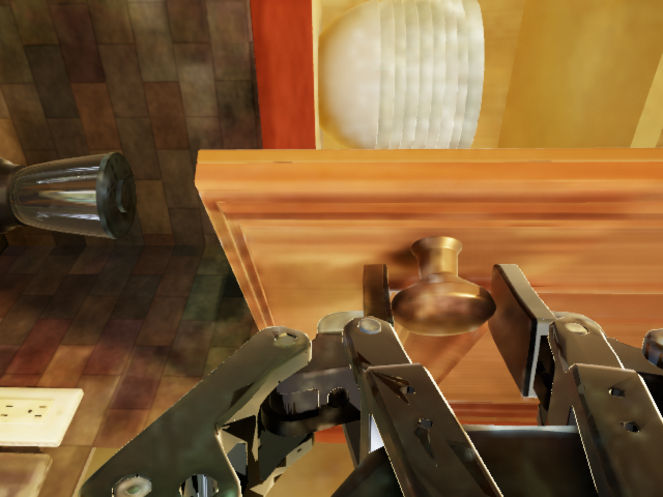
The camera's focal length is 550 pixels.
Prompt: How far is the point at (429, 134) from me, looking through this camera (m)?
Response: 0.528 meters

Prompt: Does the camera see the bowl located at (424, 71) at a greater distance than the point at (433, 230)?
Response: yes

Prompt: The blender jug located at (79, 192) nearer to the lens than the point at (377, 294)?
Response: no

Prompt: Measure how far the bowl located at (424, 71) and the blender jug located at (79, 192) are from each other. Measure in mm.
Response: 405 millimeters

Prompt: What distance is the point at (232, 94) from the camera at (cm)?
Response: 75.2 centimeters

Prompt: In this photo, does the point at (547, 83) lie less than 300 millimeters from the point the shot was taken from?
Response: no

